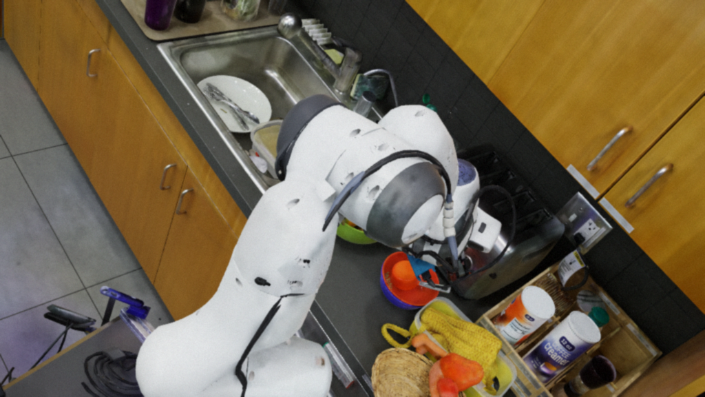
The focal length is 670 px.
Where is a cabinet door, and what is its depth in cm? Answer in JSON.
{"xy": [146, 209], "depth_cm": 201.0}
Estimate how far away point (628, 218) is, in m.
1.17
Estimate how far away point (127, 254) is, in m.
2.30
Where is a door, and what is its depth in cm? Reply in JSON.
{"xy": [60, 37], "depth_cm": 214.2}
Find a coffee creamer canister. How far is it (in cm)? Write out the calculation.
Position in the image: (581, 335)
Endpoints: (550, 331), (574, 360)
Span in the image = √((574 - 550)² + (360 - 331)²) = 38 px
Real span ≈ 7.5 cm
Depth = focal length · real span / span in the image = 670 · 7.5 / 38 = 132.2 cm
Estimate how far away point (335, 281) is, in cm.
146.8
